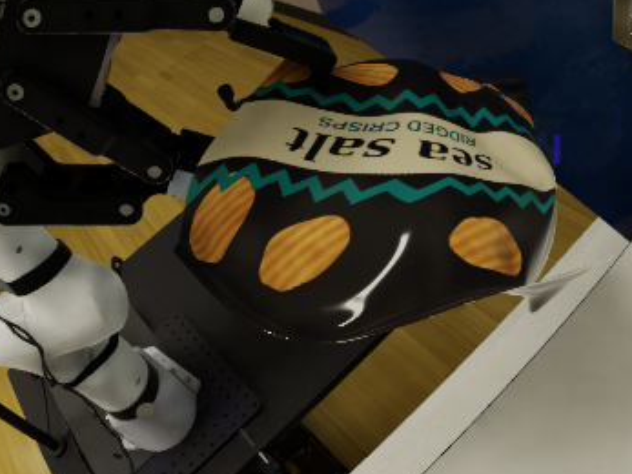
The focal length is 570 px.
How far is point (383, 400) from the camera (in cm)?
182.9
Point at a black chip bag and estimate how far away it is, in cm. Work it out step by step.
Position in the image: (316, 250)
Endpoints: (182, 220), (549, 164)
Size in the image = sqrt((549 - 182)^2 + (220 - 164)^2) = 371 px
Real size: about 11.0 cm
Depth = focal length * real size / size in the image = 570 * 11.0 / 371 = 16.9 cm
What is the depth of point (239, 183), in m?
0.163
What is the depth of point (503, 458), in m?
0.188
